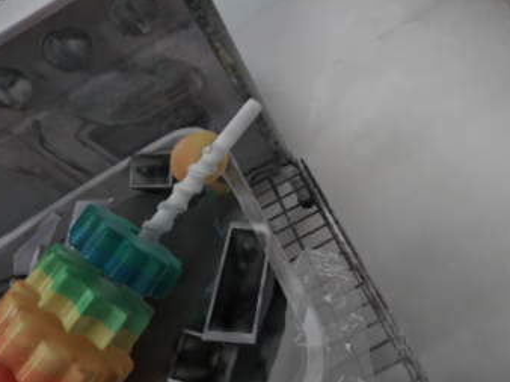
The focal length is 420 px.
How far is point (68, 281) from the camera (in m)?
0.319
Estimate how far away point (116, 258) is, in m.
0.321
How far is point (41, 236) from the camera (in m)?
0.490
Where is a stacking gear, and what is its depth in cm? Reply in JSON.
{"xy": [77, 283], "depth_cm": 32.2}
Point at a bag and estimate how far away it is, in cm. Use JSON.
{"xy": [341, 328], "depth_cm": 33.9}
